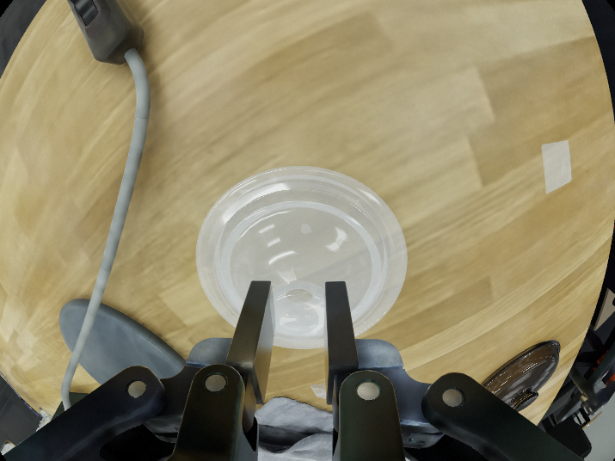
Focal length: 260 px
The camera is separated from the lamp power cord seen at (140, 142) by 3 inches.
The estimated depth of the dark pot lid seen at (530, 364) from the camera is 6 inches.
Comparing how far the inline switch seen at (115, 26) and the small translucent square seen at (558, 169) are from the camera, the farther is the small translucent square.
